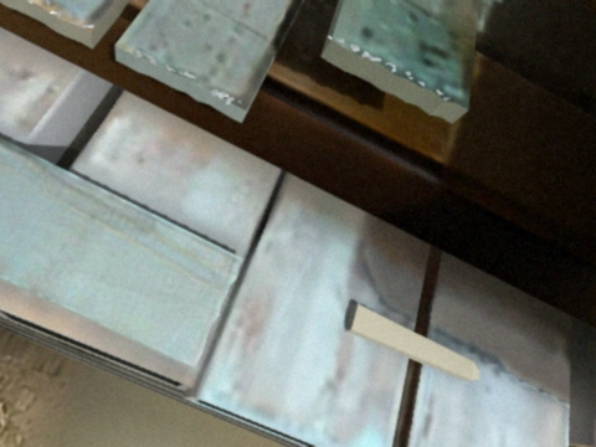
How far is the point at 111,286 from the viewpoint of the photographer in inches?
5.26

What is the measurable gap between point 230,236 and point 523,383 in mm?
131

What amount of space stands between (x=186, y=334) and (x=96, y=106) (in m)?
0.12

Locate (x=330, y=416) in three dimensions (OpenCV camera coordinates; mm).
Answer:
(11, 66, 149)

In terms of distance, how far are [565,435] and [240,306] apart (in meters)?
0.14

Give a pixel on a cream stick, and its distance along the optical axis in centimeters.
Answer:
(455, 366), 16.8 centimeters

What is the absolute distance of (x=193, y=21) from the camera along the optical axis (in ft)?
0.45

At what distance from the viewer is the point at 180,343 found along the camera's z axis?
0.14 m

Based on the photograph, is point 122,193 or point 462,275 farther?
point 462,275

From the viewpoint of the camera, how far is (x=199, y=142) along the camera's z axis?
0.17m

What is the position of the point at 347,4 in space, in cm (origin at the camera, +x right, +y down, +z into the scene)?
(1.3, -5.9, 11.9)

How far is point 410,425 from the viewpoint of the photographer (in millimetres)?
160

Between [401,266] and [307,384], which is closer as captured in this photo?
[307,384]

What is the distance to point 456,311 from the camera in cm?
18.3

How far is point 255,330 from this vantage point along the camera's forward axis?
151 millimetres

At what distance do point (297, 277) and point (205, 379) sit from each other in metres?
0.05

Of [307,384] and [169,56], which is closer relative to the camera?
[169,56]

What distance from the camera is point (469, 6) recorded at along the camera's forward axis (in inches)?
5.52
